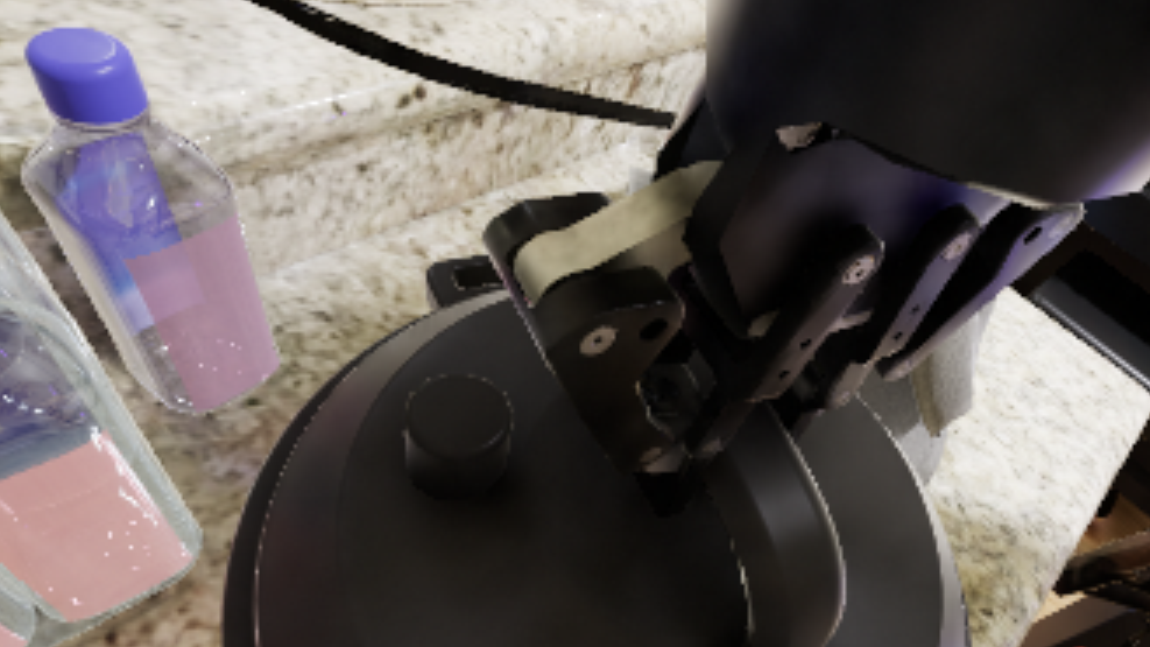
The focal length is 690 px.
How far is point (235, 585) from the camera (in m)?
0.218
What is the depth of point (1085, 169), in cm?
8.5
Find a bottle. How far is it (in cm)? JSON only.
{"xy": [180, 253], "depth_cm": 28.7}
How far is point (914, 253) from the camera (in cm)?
13.1
